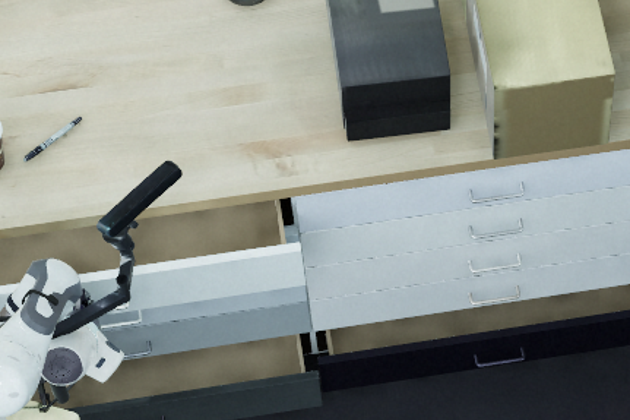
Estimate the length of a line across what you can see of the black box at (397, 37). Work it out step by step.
True span ≈ 20.6 cm
Edge pixels: (331, 47), (442, 31)
Apparent span = √((442 − 331)² + (47 − 31)²) = 112 px
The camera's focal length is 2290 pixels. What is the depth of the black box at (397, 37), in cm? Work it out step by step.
Depth = focal length × true span / apparent span = 2290 × 20.6 / 112 = 421.2 cm
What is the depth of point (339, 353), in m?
4.896
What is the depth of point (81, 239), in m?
4.352
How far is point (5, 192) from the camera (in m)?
4.211
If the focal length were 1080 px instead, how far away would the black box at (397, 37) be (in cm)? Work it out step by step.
Depth = focal length × true span / apparent span = 1080 × 20.6 / 112 = 198.6 cm
